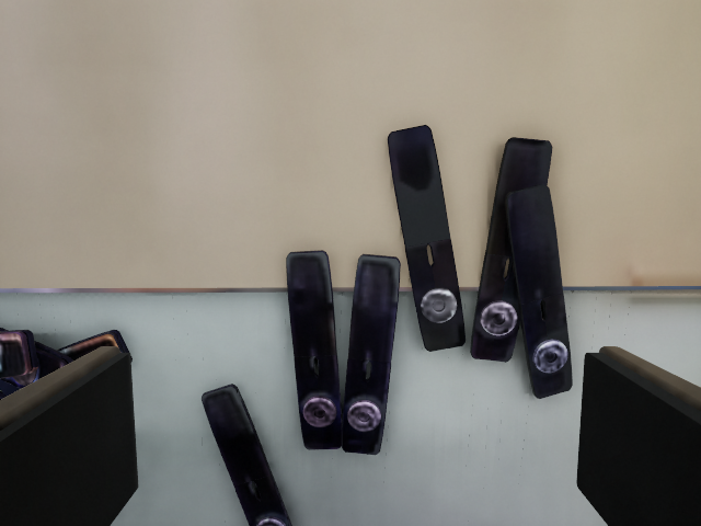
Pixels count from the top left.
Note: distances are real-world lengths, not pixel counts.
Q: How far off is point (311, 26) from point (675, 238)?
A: They're about 6.7 inches apart.
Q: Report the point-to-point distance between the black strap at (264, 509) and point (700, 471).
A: Best guess: 8.1 inches.
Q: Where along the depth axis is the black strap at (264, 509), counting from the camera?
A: Its depth is about 9.0 inches.
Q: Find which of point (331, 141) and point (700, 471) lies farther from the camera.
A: That would be point (331, 141).
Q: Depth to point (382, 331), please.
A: I'd say 8.2 inches.
